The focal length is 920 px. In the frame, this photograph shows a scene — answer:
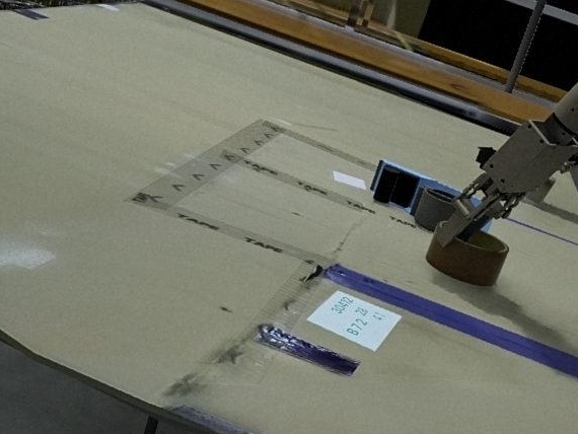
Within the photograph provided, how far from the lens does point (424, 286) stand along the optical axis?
1.082 metres

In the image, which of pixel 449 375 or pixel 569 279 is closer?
pixel 449 375

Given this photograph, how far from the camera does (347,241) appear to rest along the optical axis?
45.48 inches

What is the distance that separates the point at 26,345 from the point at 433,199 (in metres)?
0.738

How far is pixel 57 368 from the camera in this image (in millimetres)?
682

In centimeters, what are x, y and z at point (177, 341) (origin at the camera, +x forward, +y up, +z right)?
(76.7, -10.3, -9.1)

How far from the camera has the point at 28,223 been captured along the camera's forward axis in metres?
0.909

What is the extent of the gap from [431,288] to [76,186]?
0.423m

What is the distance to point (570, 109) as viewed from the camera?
1.001 meters

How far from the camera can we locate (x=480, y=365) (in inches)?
35.63

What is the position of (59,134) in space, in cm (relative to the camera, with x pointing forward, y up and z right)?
(121.6, 10.6, -29.3)

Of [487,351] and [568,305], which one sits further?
[568,305]

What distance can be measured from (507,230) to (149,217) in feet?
2.201

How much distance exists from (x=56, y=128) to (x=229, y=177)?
0.764ft

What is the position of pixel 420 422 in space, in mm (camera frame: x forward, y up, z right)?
(754, -171, 109)

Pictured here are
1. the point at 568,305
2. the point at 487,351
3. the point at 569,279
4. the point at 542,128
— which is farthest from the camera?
the point at 569,279

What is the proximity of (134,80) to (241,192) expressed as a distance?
52.9 centimetres

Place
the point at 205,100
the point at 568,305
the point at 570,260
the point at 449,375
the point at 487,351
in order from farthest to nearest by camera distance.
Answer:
the point at 205,100 → the point at 570,260 → the point at 568,305 → the point at 487,351 → the point at 449,375

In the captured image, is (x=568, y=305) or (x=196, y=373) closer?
(x=196, y=373)

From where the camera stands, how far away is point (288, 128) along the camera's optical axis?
1683mm

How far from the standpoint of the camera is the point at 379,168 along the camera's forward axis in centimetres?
141.7

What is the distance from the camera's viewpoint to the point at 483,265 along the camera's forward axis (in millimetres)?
1134

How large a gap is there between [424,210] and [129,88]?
57.5cm
